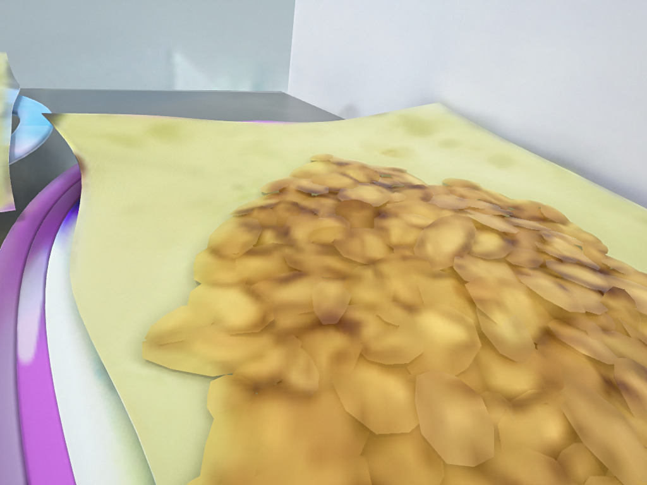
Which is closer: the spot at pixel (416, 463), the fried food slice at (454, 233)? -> The spot at pixel (416, 463).
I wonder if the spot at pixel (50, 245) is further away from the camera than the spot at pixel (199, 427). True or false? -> True.
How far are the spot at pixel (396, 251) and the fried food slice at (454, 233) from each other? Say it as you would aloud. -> Three centimetres.
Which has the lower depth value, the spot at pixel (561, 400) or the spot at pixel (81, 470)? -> The spot at pixel (81, 470).
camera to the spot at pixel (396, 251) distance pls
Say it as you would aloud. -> Eighteen centimetres.
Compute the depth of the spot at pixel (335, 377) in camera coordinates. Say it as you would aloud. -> Twelve centimetres.
